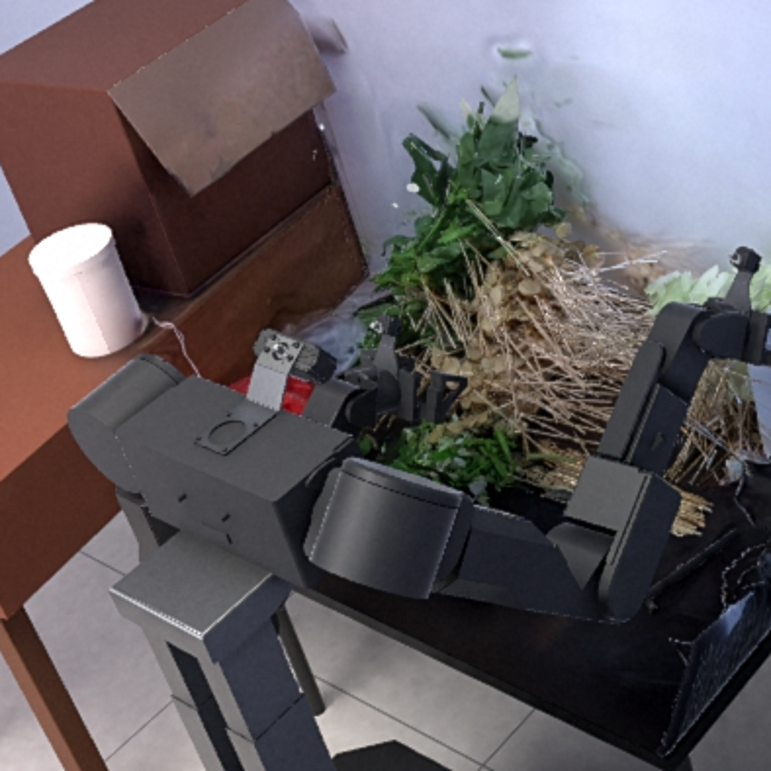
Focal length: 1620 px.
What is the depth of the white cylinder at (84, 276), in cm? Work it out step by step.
Real size ≈ 20.3 cm
Opposite edges: (62, 231), (120, 350)
Apparent size = √((120 − 62)² + (350 − 231)²) = 132 px
Depth = focal length × real size ÷ apparent size = 1620 × 20.3 ÷ 132 = 249.1 cm
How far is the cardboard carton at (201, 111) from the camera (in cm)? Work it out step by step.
Real size ≈ 56.1 cm
Opposite edges: (21, 217), (316, 45)
Apparent size = √((316 − 21)² + (217 − 45)²) = 341 px
Depth = focal length × real size ÷ apparent size = 1620 × 56.1 ÷ 341 = 266.5 cm
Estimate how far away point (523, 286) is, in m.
2.478
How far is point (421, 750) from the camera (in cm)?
264.2
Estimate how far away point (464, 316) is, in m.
2.522
